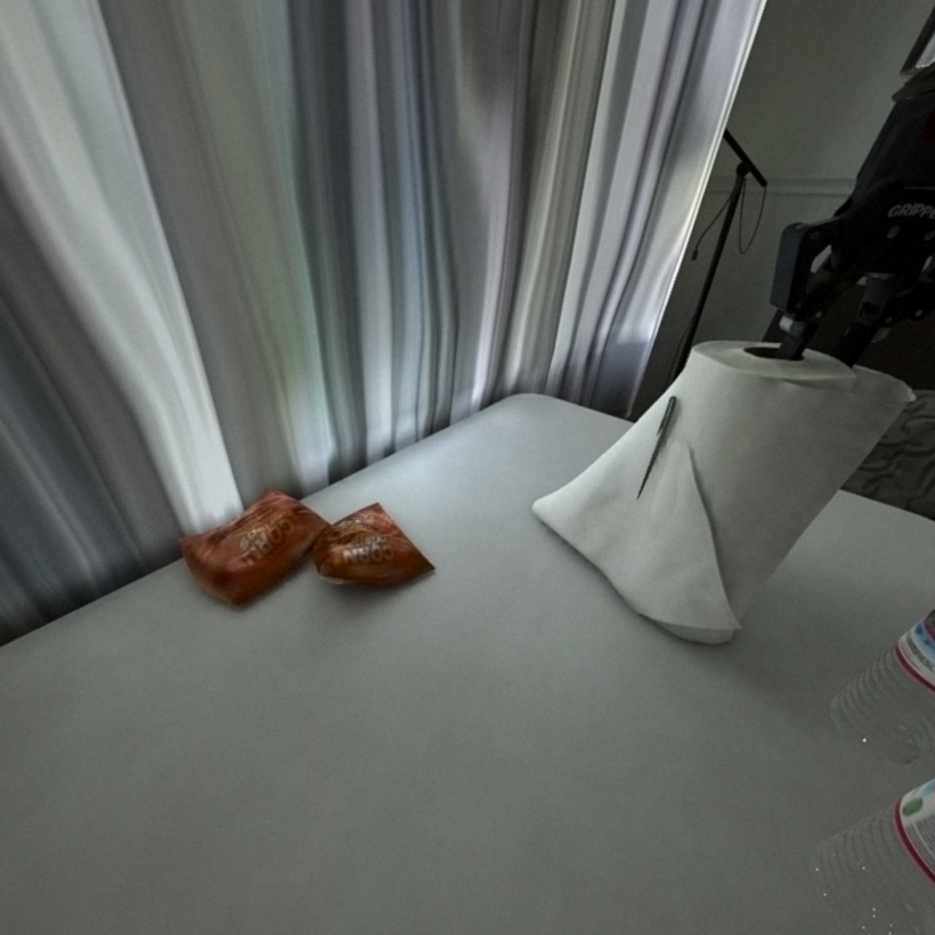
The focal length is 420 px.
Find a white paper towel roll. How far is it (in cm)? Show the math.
Pixel: (680, 537)
Endpoints: (618, 592), (793, 360)
Apparent size = √((793 − 618)² + (592 − 360)²) = 291 px
True size ≈ 28.1 cm
Depth = focal length × true size / apparent size = 420 × 28.1 / 291 = 40.6 cm
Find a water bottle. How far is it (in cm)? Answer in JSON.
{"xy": [877, 714], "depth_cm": 35.1}
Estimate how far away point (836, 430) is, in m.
0.316
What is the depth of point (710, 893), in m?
0.296
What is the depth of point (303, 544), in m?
0.539
